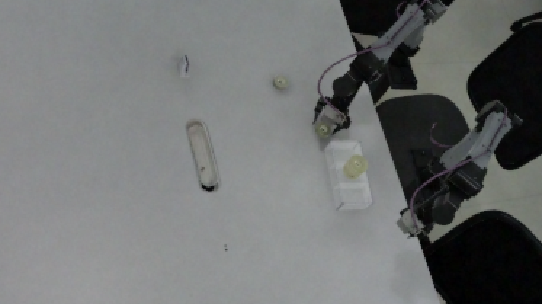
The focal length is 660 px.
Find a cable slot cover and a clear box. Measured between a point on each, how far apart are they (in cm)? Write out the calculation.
Cable slot cover: at (204, 149), depth ≈ 190.6 cm
Clear box: at (336, 201), depth ≈ 197.8 cm
Offset across the image ≈ 40.9 cm
Depth offset = 197.8 − 190.6 = 7.2 cm
Straight-line distance = √(offset across the image² + depth offset²) = √(40.9² + 7.2²) = 41.5 cm
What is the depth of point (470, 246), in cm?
212.3
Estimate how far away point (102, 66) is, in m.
1.859
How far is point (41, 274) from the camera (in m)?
1.594
